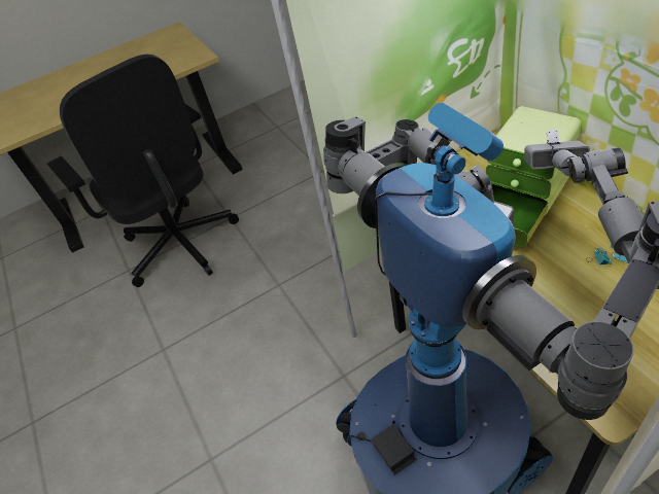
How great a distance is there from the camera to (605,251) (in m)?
1.47

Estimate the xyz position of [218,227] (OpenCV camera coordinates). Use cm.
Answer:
(-60.4, -10.4, 292.6)

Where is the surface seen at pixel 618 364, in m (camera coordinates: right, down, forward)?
(0.420, 0.172, 0.781)

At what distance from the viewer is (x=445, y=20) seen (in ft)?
4.96

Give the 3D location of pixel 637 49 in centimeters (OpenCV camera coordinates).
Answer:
(74.2, -47.4, 129.0)

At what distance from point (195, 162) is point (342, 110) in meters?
1.23

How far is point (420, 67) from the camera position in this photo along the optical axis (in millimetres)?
1570

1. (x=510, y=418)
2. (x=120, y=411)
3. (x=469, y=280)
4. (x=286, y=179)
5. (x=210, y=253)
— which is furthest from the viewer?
(x=286, y=179)

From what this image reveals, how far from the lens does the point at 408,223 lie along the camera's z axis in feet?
3.37

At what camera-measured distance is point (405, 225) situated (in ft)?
3.40

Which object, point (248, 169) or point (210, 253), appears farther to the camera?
point (248, 169)

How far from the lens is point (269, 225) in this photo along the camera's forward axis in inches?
113.00

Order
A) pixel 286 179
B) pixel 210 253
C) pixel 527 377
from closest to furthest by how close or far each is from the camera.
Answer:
pixel 527 377 < pixel 210 253 < pixel 286 179

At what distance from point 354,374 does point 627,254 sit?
1363mm

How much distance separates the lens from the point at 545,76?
5.121ft

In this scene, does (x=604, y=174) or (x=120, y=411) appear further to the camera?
(x=120, y=411)

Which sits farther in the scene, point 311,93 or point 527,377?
point 527,377

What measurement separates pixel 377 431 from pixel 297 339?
28.32 inches

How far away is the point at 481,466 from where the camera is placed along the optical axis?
1.59 m

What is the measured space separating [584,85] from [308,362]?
1.45 meters

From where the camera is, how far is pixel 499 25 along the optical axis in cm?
163.0

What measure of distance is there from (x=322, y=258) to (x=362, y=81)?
126.8cm

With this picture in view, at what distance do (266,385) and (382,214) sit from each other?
1330mm
